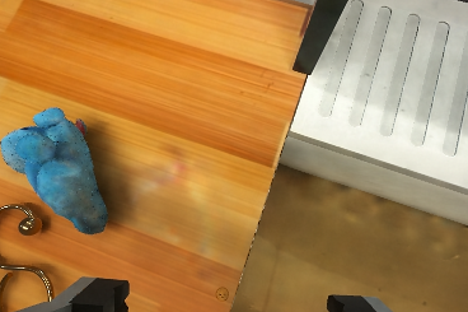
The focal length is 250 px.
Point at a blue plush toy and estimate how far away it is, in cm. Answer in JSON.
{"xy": [57, 154], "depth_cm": 11.8}
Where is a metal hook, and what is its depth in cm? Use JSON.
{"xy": [28, 226], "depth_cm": 13.5}
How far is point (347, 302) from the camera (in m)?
0.074
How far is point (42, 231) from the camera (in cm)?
14.5
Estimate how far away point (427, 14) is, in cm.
16.2
